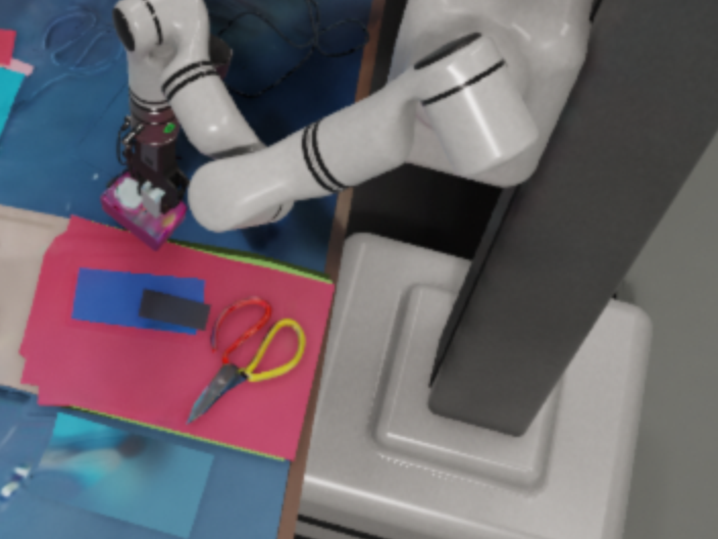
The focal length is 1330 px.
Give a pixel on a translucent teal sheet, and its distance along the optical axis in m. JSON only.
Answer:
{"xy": [103, 462], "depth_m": 1.556}

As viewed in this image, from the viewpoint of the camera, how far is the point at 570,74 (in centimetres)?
134.3

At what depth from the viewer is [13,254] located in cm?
167.5

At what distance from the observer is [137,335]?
5.374 ft

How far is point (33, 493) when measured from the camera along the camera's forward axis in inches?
60.07

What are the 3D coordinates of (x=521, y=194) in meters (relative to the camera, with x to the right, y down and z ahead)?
(0.187, -0.086, 1.568)

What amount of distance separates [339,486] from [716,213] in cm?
114.4

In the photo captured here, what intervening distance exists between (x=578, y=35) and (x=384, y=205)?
4.472 ft

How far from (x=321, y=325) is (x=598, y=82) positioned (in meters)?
0.503

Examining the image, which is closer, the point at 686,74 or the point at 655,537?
the point at 686,74

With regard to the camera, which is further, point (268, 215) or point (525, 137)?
point (268, 215)

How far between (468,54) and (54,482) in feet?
2.407

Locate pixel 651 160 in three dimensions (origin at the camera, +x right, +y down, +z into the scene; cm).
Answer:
(30.9, -11.5, 144.1)

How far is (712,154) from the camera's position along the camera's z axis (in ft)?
9.362

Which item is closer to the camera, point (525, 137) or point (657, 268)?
point (525, 137)

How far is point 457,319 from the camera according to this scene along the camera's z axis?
1.900 metres

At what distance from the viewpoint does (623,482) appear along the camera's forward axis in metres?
2.121

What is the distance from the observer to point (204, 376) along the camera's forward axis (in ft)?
5.327
